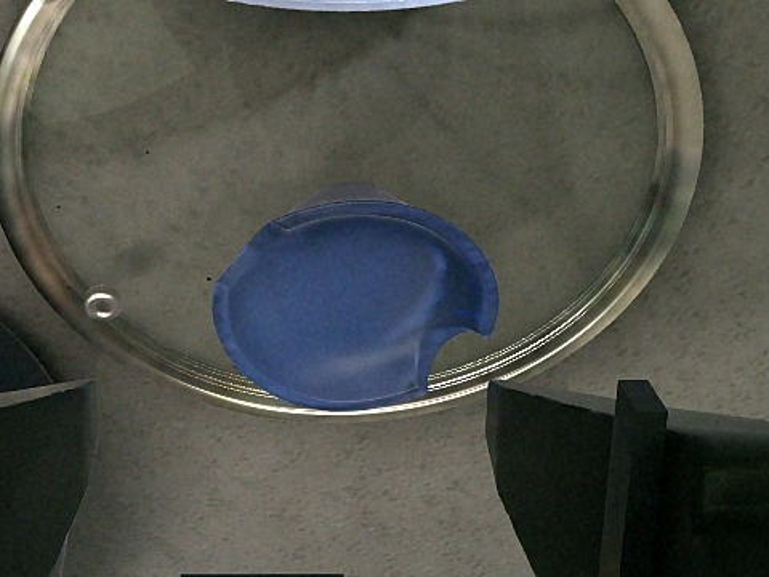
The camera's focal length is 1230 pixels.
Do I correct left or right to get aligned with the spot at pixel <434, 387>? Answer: Right, that's it.
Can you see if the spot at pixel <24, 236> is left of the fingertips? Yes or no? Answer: Yes
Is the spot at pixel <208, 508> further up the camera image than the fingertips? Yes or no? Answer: No.
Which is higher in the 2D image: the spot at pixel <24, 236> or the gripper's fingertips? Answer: The spot at pixel <24, 236> is higher in the 2D image.
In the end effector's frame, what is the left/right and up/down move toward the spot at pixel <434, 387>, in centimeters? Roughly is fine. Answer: Shift 4 cm to the right and 6 cm down.
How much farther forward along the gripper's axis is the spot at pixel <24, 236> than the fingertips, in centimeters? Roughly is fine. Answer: It's 11 cm.
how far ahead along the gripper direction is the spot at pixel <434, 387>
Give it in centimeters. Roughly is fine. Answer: That'd be 13 cm.
